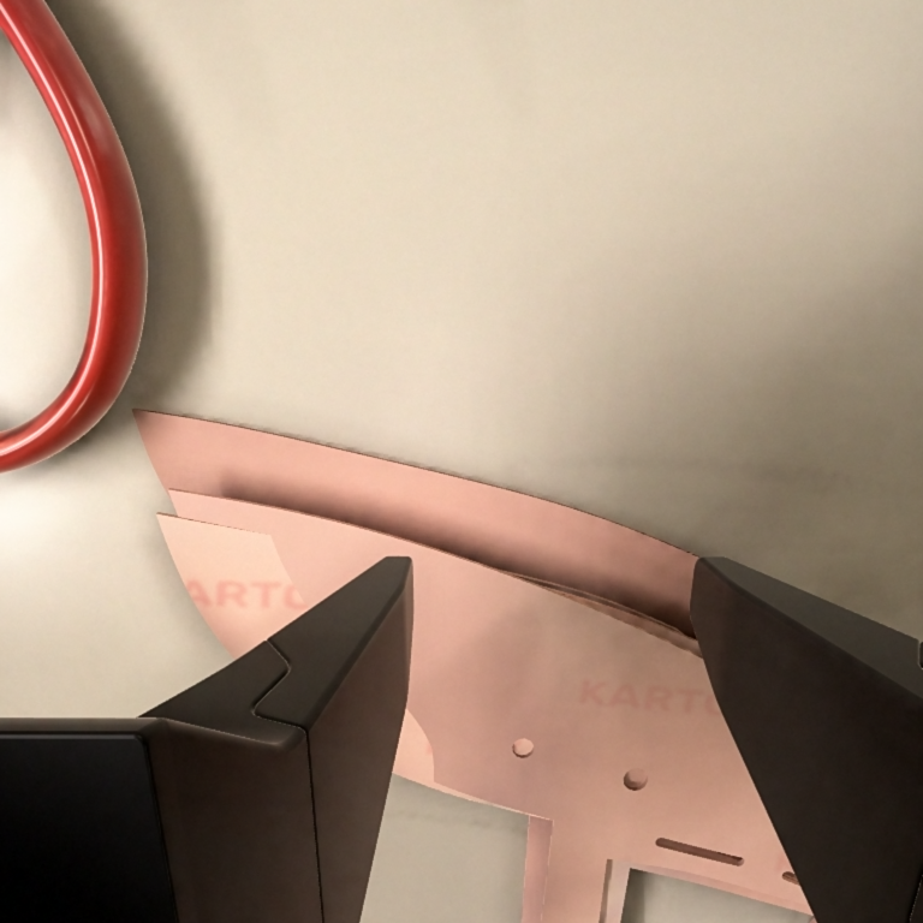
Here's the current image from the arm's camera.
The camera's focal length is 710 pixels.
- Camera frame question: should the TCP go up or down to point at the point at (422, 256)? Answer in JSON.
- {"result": "up"}
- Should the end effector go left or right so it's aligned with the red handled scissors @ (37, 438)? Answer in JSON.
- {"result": "left"}
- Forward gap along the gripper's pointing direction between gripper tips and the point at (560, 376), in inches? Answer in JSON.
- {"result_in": 1.7}
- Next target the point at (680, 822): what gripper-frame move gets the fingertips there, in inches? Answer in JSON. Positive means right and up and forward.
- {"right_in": 1.3, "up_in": -2.8, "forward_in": 0.9}
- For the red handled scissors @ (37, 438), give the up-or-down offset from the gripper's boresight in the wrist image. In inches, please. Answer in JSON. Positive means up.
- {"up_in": 0.7}
